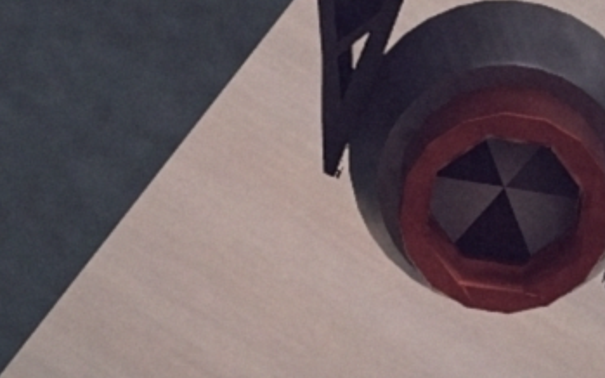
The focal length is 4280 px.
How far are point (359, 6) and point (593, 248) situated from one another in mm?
39

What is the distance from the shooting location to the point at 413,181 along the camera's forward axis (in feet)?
1.476

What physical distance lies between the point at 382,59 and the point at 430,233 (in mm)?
23

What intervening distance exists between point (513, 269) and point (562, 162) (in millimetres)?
16

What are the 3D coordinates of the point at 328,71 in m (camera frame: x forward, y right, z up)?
(0.464, 0.003, 0.013)

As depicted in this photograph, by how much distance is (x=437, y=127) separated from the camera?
1.480 feet

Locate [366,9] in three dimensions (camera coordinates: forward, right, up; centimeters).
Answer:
(46.3, 0.7, 1.9)

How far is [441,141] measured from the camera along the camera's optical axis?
448 mm

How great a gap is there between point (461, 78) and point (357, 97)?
1.5cm

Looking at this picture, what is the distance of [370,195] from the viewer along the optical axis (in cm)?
46.2

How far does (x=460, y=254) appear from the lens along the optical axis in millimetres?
460

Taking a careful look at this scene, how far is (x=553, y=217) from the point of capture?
460mm

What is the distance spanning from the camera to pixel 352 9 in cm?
46.8

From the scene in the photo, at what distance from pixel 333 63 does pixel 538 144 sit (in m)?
0.027

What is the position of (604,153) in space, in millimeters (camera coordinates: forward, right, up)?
(456, 32, 4)

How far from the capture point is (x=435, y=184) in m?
0.459

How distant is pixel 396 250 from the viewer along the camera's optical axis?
0.463 meters
